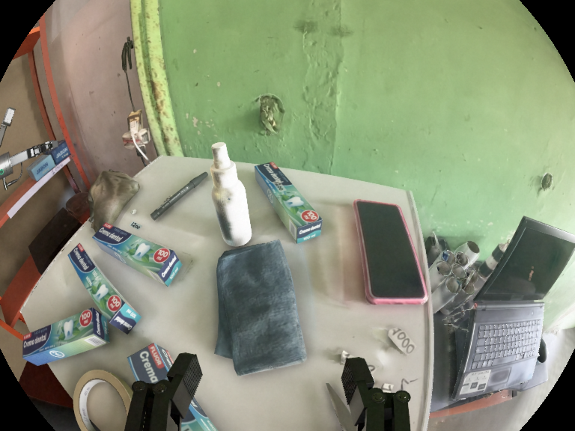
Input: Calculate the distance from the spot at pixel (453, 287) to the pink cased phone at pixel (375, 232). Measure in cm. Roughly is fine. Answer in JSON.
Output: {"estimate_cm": 35}
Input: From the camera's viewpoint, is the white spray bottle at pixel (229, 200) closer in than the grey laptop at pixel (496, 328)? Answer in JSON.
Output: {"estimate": true}
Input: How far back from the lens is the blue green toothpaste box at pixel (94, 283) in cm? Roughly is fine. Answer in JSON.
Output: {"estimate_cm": 20}
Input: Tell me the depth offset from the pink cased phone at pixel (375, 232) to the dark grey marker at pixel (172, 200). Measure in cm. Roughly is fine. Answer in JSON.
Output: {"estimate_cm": 7}
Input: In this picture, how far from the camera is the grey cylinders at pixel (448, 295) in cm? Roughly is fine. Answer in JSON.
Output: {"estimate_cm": 39}
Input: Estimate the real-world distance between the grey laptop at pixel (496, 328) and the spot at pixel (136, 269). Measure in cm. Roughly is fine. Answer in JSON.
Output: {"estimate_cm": 75}
